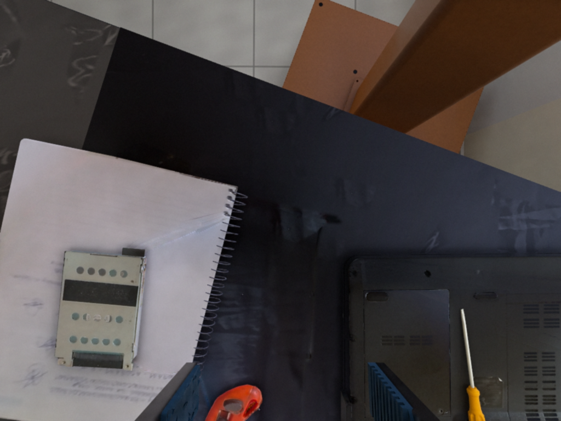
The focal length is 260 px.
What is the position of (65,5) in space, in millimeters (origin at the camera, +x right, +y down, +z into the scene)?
(-848, -809, 1032)

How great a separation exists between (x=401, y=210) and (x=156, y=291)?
0.922 feet

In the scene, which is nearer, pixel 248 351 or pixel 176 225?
pixel 176 225

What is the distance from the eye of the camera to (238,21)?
103.4 cm

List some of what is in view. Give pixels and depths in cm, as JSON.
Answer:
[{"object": "orange utility knife", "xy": [248, 396], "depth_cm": 28.4}, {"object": "silver hard drive", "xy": [99, 317], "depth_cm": 25.7}, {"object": "yellow handled screwdriver", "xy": [474, 412], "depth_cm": 25.0}]

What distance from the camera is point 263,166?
0.982ft

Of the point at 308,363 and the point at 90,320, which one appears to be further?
the point at 308,363

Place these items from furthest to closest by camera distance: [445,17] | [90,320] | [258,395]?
[445,17] > [258,395] > [90,320]

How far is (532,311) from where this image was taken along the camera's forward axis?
0.263 m

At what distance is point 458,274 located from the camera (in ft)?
0.875

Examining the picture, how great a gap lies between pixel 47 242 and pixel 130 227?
0.264 ft

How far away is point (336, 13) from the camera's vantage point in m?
0.774

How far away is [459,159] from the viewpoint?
0.299 meters

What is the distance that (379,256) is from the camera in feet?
0.922

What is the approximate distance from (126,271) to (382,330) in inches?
10.25

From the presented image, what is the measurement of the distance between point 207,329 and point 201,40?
1114 millimetres

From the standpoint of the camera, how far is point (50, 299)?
0.263 m

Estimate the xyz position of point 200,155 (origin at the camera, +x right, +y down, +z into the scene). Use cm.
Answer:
(-9.2, -6.3, 29.9)
